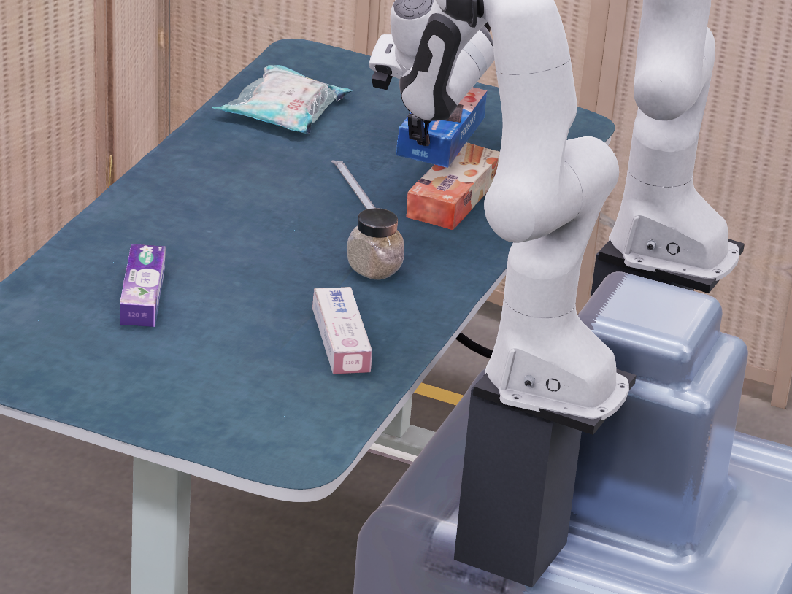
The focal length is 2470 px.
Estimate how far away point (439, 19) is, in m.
3.805
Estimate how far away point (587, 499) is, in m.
4.100
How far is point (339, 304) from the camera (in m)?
3.926
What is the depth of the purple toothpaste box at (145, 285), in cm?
403.0
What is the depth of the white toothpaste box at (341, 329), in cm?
413.6
